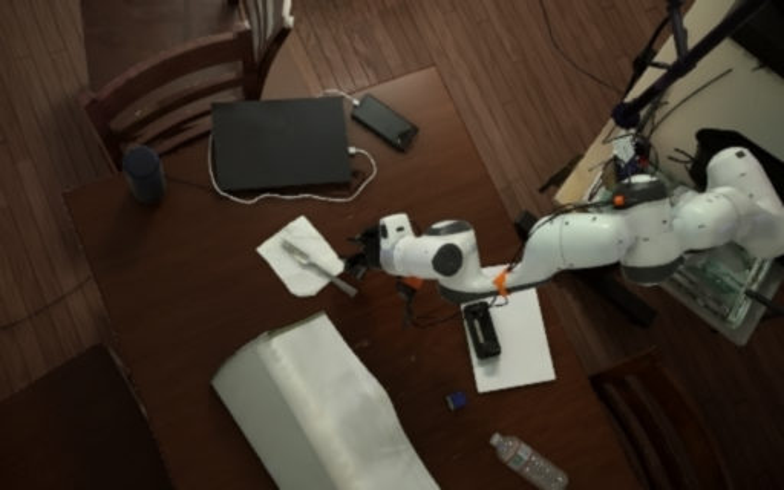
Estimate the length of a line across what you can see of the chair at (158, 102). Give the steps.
Real size ~ 41.8 cm
Endpoints: (94, 136), (254, 52)
Apparent size = sqrt((254 - 94)**2 + (136 - 52)**2) = 181 px
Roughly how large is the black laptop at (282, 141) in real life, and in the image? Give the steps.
Real size ~ 32.6 cm
Endpoints: (214, 147), (347, 137)
Apparent size = sqrt((347 - 214)**2 + (147 - 137)**2) = 133 px
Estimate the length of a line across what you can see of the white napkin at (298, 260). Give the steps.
Real size ~ 14.2 cm
Endpoints: (279, 276), (324, 240)
Apparent size = sqrt((324 - 279)**2 + (276 - 240)**2) = 58 px
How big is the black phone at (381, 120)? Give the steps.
Real size ~ 16.5 cm
Endpoints: (358, 105), (411, 141)
Apparent size = sqrt((411 - 358)**2 + (141 - 105)**2) = 64 px
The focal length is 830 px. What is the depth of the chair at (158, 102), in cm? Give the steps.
Depth = focal length * real size / apparent size = 830 * 41.8 / 181 = 191.7 cm
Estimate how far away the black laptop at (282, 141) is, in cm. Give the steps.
Depth = focal length * real size / apparent size = 830 * 32.6 / 133 = 203.4 cm
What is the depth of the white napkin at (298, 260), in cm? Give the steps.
Depth = focal length * real size / apparent size = 830 * 14.2 / 58 = 203.2 cm
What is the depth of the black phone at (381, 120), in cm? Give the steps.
Depth = focal length * real size / apparent size = 830 * 16.5 / 64 = 214.0 cm
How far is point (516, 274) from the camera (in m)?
1.69
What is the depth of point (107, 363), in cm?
214.8
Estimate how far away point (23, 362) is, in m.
2.53
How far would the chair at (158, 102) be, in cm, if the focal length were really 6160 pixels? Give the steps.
Depth = focal length * real size / apparent size = 6160 * 41.8 / 181 = 1422.6 cm
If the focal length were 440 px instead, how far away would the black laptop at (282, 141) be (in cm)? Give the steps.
Depth = focal length * real size / apparent size = 440 * 32.6 / 133 = 107.8 cm
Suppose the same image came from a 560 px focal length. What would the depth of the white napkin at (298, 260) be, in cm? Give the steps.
Depth = focal length * real size / apparent size = 560 * 14.2 / 58 = 137.1 cm
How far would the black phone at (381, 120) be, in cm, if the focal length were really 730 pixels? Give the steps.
Depth = focal length * real size / apparent size = 730 * 16.5 / 64 = 188.2 cm
